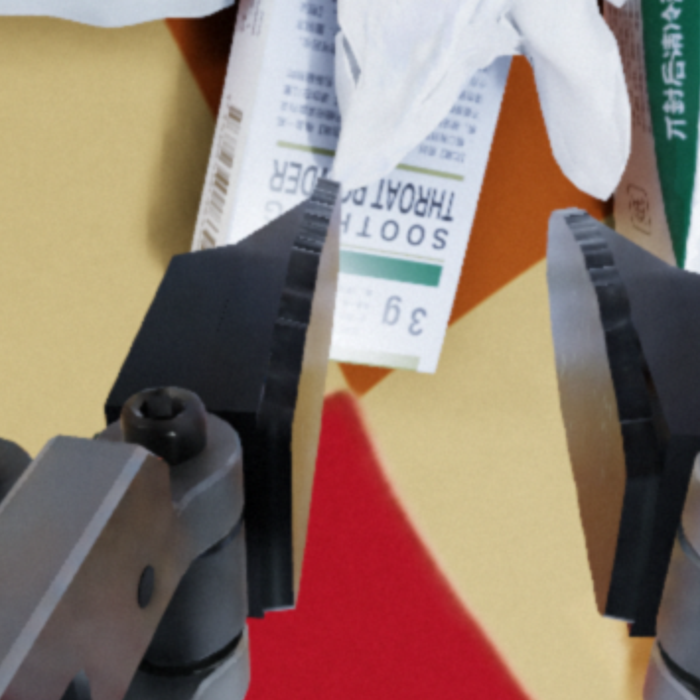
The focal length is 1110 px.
Relative to the end effector, point <286, 121> falls on the left.
Only counting the approach direction, point <286, 121> is forward of the fingertip plane by 0.08 metres.
